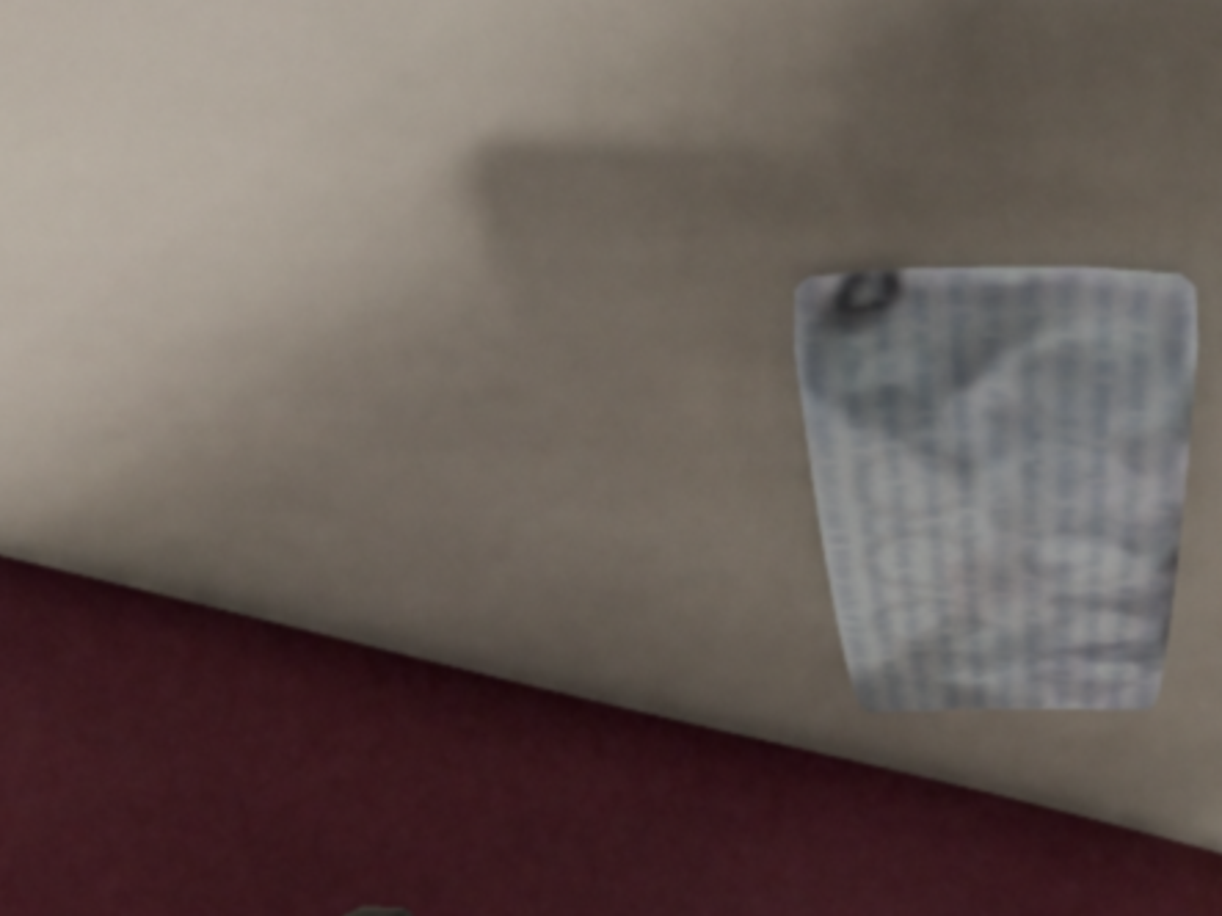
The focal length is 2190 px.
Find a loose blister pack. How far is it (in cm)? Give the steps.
Location: (1063, 561)
Opposite edges: (814, 489), (1185, 489)
Apparent size = 1185 − 814 = 371 px
Physical size ≈ 3.3 cm
Depth = focal length × physical size ÷ apparent size = 2190 × 3.3 ÷ 371 = 19.5 cm
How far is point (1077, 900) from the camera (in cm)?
26.1
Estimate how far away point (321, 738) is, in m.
0.223
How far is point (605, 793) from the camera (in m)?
0.237
